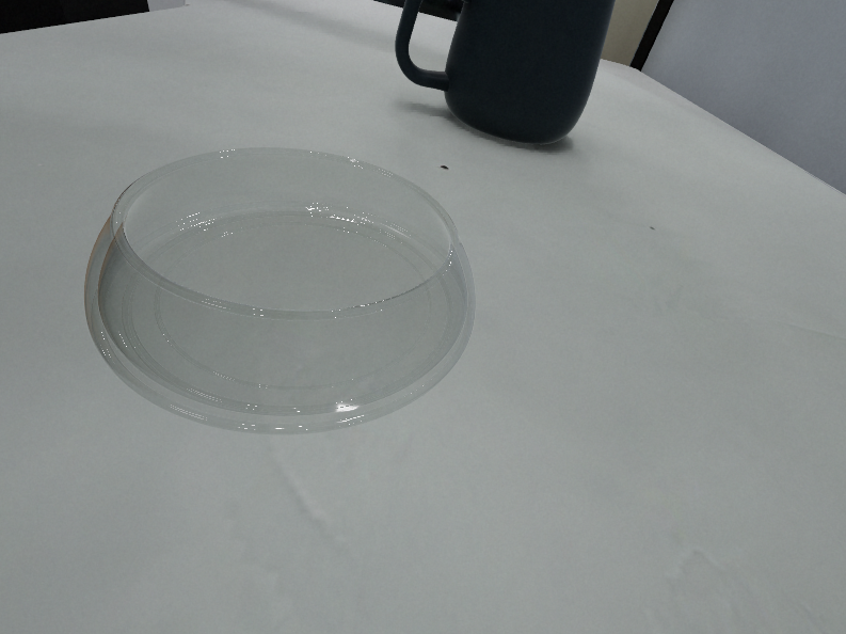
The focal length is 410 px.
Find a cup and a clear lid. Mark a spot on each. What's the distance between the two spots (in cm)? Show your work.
Cup: pixel (543, 27), depth ≈ 21.3 cm
Clear lid: pixel (291, 304), depth ≈ 10.6 cm
Gap across the image ≈ 17.8 cm
Depth gap = 21.3 - 10.6 = 10.7 cm
Total distance = sqrt(gap across the image^2 + depth gap^2) = sqrt(17.8^2 + 10.7^2) = 20.8 cm
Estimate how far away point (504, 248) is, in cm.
15.5
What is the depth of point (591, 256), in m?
0.165
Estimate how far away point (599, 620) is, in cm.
6.8
